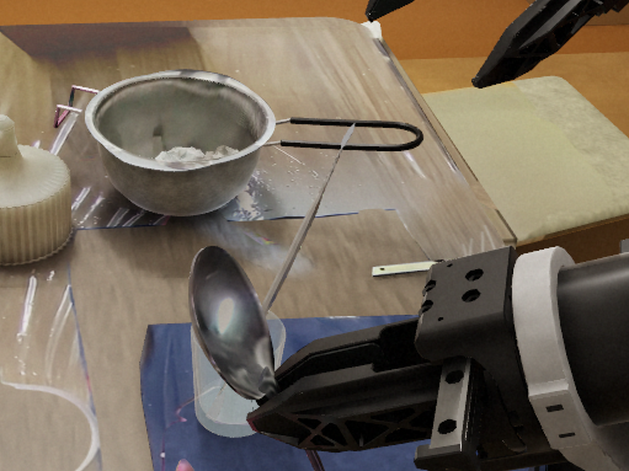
1. Could you figure out which of the metal pot seen at 124,110 and the cream ribbed cylinder seen at 15,207 is farther away?
The metal pot
2. Could you figure out which of the silver spoon seen at 234,306 and the surface at 571,428 is farther away?
The silver spoon seen at 234,306
3. Could you figure out which of the surface at 608,282 and the surface at 314,205 is farther away?
The surface at 314,205
4. How far is the surface at 336,410 away from the surface at 488,465?
About 0.051 m
5. Give an estimate of the distance between the silver spoon seen at 234,306 and the surface at 234,387.
About 0.033 m
6. I want to know how far the surface at 454,283 is from the camera.
About 0.351 m
7. I want to know how far the surface at 336,410 is from the camera.
About 0.365 m
